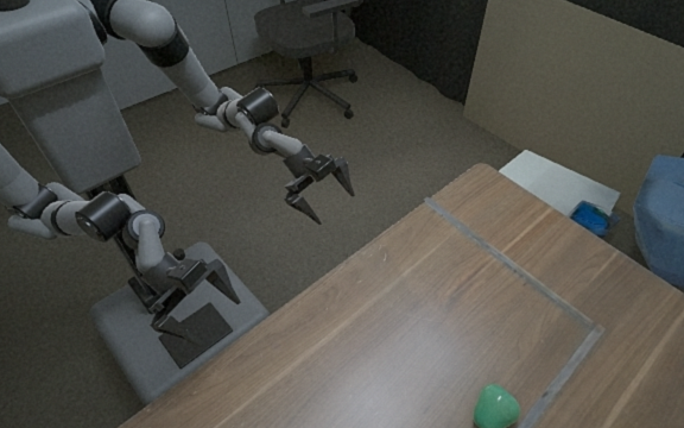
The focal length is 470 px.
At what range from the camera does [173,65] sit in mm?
978

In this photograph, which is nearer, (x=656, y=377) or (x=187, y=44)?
(x=656, y=377)

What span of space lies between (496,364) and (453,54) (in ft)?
6.993

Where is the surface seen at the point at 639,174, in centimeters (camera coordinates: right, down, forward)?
(136.7, -18.3, 207.5)

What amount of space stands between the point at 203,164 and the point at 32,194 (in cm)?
159.0

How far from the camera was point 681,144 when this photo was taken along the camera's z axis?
1.866 m

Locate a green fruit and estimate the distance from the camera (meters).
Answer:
(502, 406), 0.751 meters

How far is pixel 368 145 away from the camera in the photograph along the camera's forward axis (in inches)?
101.27

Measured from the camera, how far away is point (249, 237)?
7.137ft

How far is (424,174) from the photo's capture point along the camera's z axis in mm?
2424

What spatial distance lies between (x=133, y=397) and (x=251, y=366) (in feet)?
3.542

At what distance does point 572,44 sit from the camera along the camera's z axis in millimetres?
2001

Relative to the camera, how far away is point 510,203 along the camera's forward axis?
3.687ft

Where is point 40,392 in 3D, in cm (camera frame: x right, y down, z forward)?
(-105.3, 62.6, 174.3)

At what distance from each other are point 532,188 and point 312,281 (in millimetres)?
1000

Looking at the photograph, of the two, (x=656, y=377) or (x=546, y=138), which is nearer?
(x=656, y=377)

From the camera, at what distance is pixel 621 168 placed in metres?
2.127
